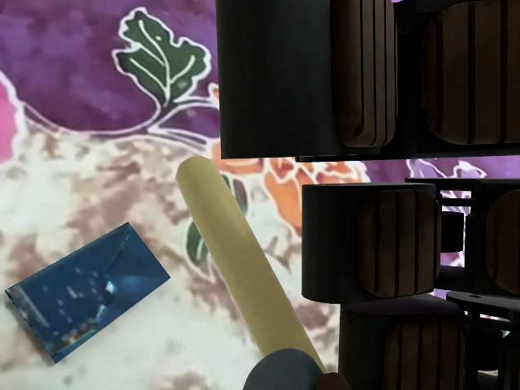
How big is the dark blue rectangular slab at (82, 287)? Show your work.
Actual size: about 5.3 cm
Endpoints: (30, 327), (144, 242)
Apparent size = sqrt((144 - 30)^2 + (327 - 242)^2) = 142 px
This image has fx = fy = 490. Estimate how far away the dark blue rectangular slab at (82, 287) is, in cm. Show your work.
Depth = focal length * actual size / apparent size = 490 * 5.3 / 142 = 18.3 cm
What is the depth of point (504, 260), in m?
0.082
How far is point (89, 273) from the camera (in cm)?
18.4
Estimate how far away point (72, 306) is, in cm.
17.4
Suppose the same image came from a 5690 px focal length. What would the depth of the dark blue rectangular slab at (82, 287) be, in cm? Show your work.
Depth = focal length * actual size / apparent size = 5690 * 5.3 / 142 = 212.4 cm
